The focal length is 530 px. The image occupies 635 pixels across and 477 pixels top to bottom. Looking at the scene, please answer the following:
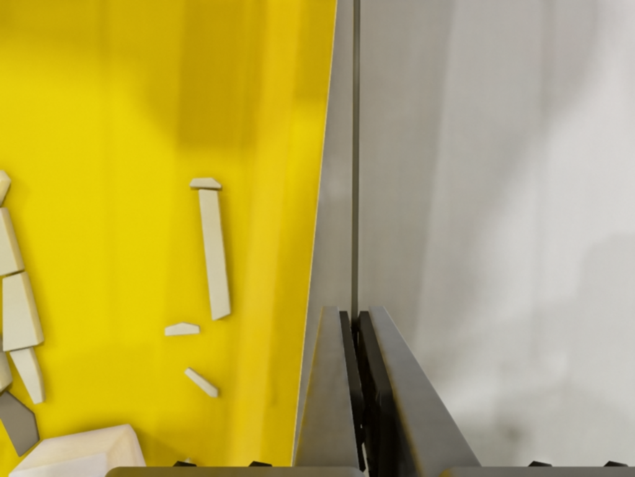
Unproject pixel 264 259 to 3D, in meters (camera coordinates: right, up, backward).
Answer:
(-0.016, -0.007, -0.166)

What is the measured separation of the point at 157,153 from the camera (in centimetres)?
18.6

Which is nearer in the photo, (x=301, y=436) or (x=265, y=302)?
(x=301, y=436)

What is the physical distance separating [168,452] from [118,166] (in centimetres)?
10.6

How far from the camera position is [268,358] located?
157 millimetres

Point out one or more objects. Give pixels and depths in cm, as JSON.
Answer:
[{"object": "foam shaving", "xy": [203, 383], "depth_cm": 19.2}, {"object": "foam strip", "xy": [18, 310], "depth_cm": 18.6}, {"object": "thin rod", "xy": [355, 2], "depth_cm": 11.6}]

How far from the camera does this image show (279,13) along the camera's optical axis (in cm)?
16.3

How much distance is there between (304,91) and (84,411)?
0.463ft

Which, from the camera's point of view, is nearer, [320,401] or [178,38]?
[320,401]

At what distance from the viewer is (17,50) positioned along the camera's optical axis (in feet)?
0.598

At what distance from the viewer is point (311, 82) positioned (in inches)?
5.82

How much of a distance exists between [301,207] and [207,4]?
0.083 meters

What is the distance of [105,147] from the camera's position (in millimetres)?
186

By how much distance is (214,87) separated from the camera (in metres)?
0.184

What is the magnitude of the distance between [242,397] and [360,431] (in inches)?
4.03

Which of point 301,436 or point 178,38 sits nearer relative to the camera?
point 301,436

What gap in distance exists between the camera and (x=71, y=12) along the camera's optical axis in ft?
0.594

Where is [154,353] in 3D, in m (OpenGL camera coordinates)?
(-0.059, -0.042, -0.194)
